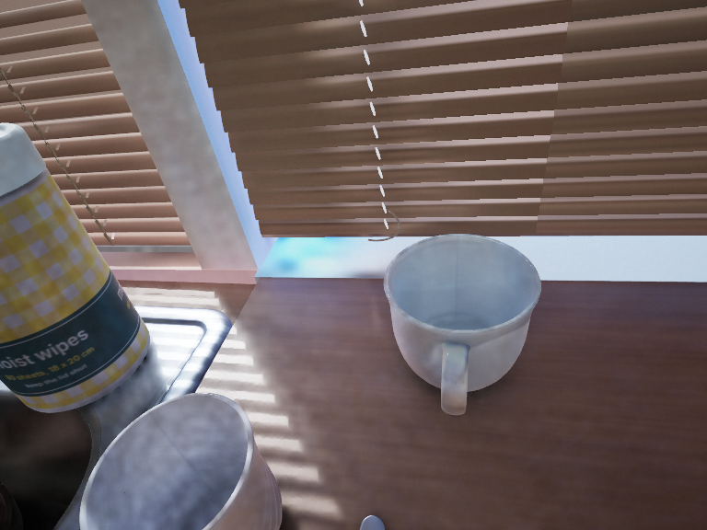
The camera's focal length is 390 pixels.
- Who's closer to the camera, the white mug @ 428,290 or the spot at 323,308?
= white mug @ 428,290
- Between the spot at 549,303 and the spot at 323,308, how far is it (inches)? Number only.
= 8.2
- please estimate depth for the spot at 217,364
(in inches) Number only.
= 13.6
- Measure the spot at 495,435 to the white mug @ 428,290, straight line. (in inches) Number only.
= 4.8
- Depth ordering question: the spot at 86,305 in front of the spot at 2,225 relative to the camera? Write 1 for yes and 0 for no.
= 0
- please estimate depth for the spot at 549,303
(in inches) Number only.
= 13.7
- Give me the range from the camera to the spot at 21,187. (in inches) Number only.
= 9.9
